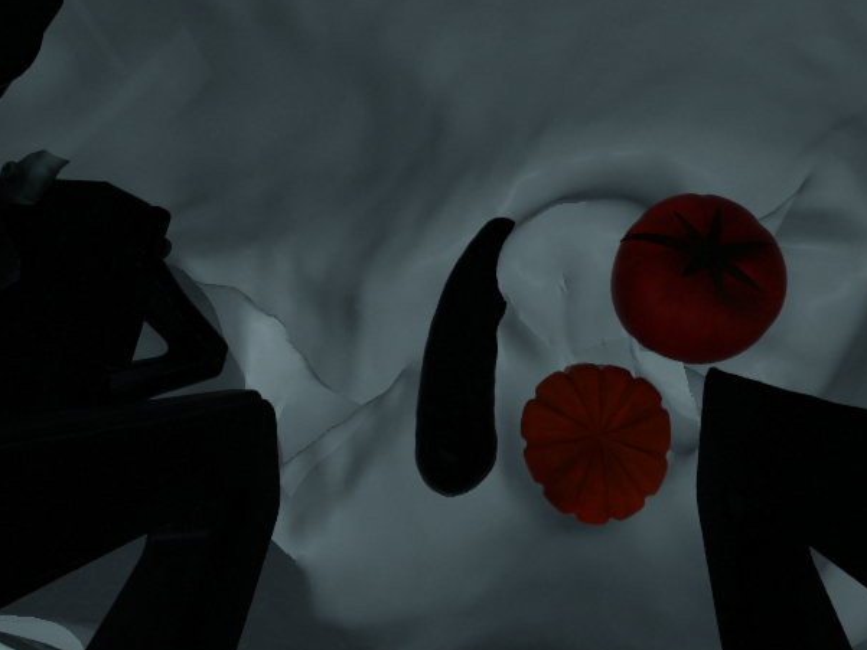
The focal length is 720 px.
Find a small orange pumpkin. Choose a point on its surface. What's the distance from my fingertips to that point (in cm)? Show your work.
Where the fingertips would meet: pixel (484, 442), depth ≈ 8.3 cm
Small orange pumpkin: pixel (619, 463), depth ≈ 30.1 cm
Forward = object depth - fingertip depth = 30.1 - 8.3 = 21.8 cm
Right of the fingertips ≈ 4.3 cm
Down from the fingertips ≈ 4.7 cm
Straight-line distance = sqrt(forward^2 + right^2 + down^2) = sqrt(21.8^2 + 4.3^2 + 4.7^2) = 22.7 cm
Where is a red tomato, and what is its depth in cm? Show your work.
Position in the image: (724, 291)
Edge pixels: (644, 347), (751, 213)
Span in the image = sqrt((751 - 644)^2 + (347 - 213)^2) = 171 px
Actual span ≈ 7.6 cm
Depth = focal length * actual span / span in the image = 720 * 7.6 / 171 = 32.0 cm
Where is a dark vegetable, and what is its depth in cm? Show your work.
Position in the image: (469, 340)
Edge pixels: (451, 496), (471, 240)
Span in the image = sqrt((471 - 451)^2 + (496 - 240)^2) = 257 px
Actual span ≈ 12.2 cm
Depth = focal length * actual span / span in the image = 720 * 12.2 / 257 = 34.2 cm
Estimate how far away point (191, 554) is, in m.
0.07
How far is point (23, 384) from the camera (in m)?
0.18
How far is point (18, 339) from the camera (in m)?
0.18
